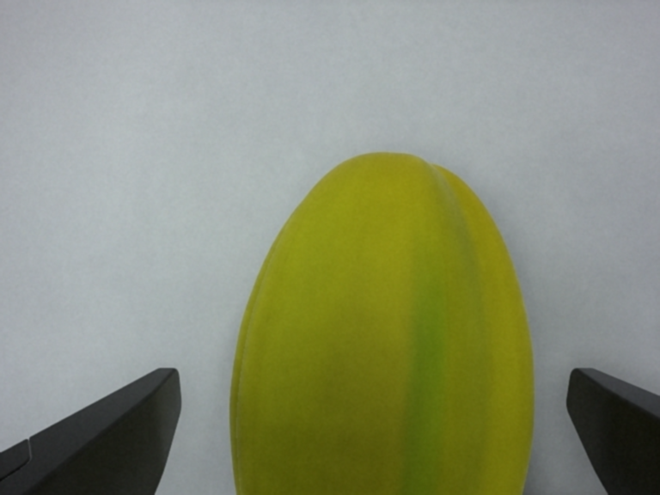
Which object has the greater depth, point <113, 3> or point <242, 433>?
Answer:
point <113, 3>
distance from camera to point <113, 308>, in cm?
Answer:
~18.3 cm
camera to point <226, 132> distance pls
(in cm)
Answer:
~18.3 cm
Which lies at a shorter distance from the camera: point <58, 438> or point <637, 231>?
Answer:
point <58, 438>
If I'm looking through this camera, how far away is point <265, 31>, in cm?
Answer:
~18.7 cm
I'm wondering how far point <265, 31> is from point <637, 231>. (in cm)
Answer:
~14.1 cm
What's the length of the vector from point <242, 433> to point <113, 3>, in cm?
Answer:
~20.4 cm
